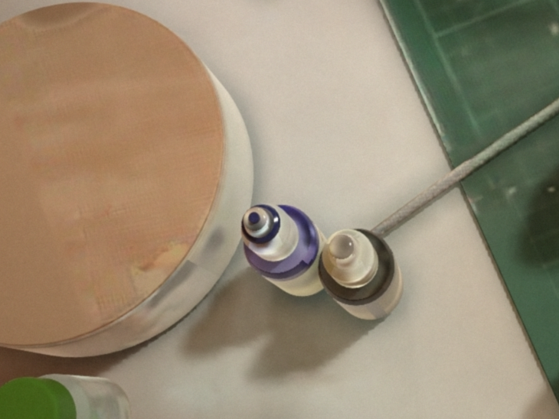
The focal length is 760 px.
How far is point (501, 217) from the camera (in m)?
0.279
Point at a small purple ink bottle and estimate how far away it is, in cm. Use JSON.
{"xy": [298, 248], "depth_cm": 23.8}
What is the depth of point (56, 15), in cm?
29.5
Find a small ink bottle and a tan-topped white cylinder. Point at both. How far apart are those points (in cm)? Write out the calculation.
Small ink bottle: at (370, 279), depth: about 22.8 cm
Tan-topped white cylinder: at (106, 225), depth: about 26.1 cm
Offset across the image: about 9.0 cm
Depth offset = 26.1 - 22.8 = 3.3 cm
Straight-line distance = sqrt(offset across the image^2 + depth offset^2) = sqrt(9.0^2 + 3.3^2) = 9.6 cm
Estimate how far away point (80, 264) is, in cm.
25.8
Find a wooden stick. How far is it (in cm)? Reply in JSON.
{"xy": [462, 173], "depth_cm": 28.2}
